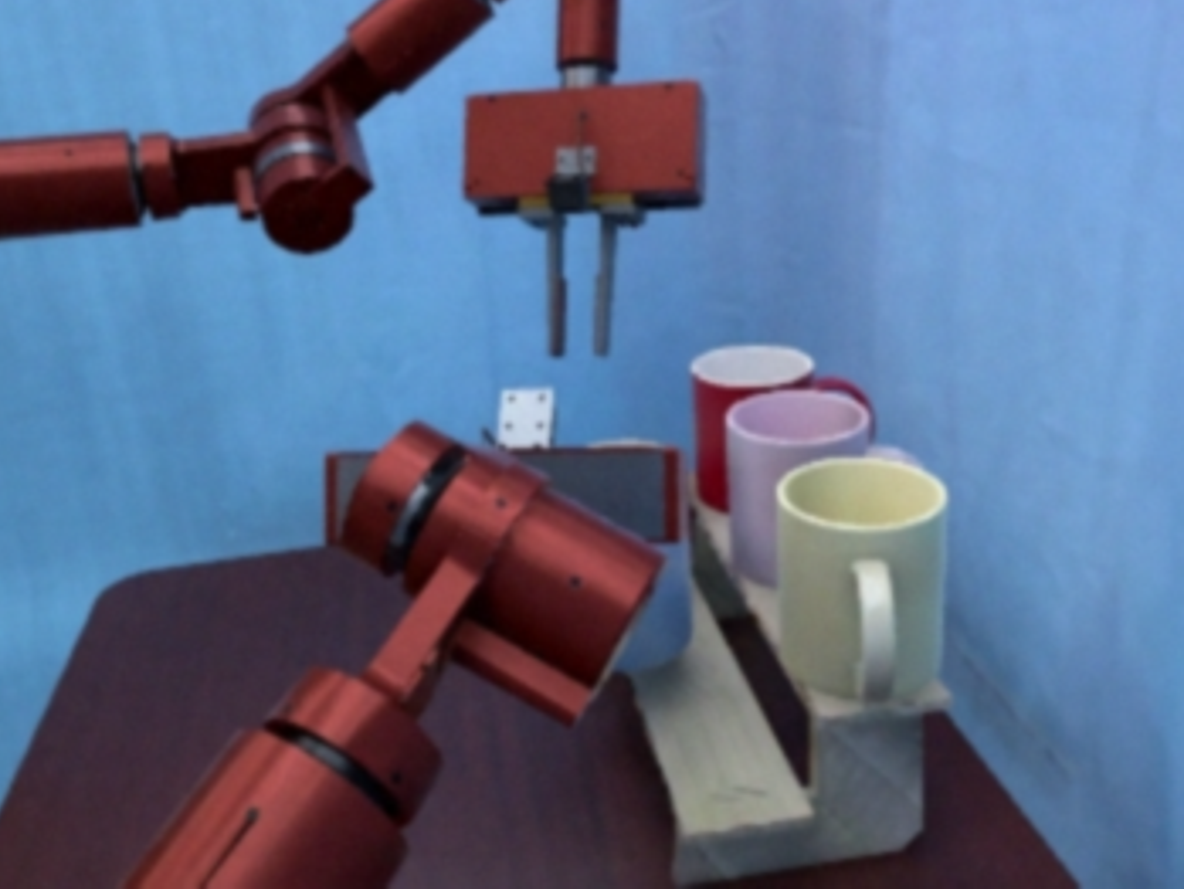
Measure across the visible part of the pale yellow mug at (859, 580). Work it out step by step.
Physical span: about 7.8 cm
Endpoints: (777, 580), (942, 580)
Span in the image = 942 - 777 = 165 px
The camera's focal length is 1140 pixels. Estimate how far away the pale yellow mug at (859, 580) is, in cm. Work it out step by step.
Distance from the camera = focal length * physical span / span in the image = 1140 * 7.8 / 165 = 53.9 cm
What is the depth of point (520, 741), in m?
0.73
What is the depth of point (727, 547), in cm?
72.3
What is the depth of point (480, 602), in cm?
34.9
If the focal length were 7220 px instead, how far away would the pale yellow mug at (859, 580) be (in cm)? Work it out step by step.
Distance from the camera = focal length * physical span / span in the image = 7220 * 7.8 / 165 = 341.3 cm
